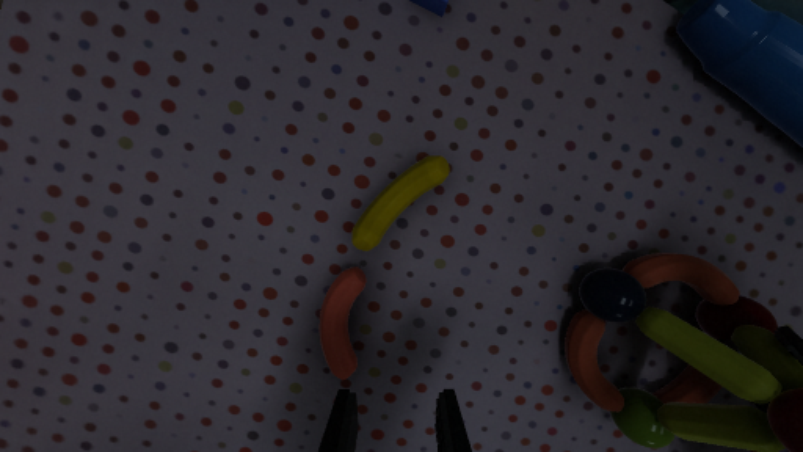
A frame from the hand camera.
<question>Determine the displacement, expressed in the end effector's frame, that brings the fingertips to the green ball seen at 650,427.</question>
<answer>right 16.3 centimetres; down 6.9 centimetres; forward 4.0 centimetres</answer>
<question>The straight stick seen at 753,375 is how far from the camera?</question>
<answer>about 12.5 centimetres</answer>
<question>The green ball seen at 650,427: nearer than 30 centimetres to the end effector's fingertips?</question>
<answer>yes</answer>
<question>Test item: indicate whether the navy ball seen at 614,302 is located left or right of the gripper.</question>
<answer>right</answer>
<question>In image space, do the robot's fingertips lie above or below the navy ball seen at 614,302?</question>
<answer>below</answer>
